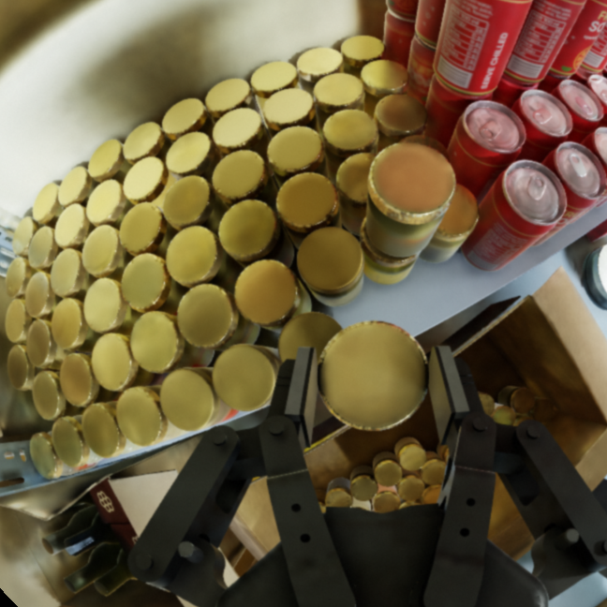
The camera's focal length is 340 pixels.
I need to know: is the spot at column 178, row 462 nearer the camera than the soda can seen at column 495, row 243 is? Answer yes or no. No
Tell me the distance from the camera to the spot at column 190, row 352. I need it in centimetres. Digits only. 27
The spot at column 426, row 374 or the spot at column 73, row 200: which one is nearer the camera? spot at column 426, row 374
camera to the spot at column 188, row 169 distance pls
I need it in centimetres. Digits only. 28
How far is the spot at column 347, row 96 from the soda can seen at column 495, row 243? I need it in centimetres. Digits only. 19
How far does the spot at column 360, row 116 lie from the point of view of this shot? I need it in centimetres. Digits only. 26
How far is the spot at column 347, row 96 from where the picture was taken? I need it in centimetres. Digits only. 27
Checking: how far is the spot at column 73, row 200 from the spot at column 426, row 374? I need it in centimetres. Digits only. 38
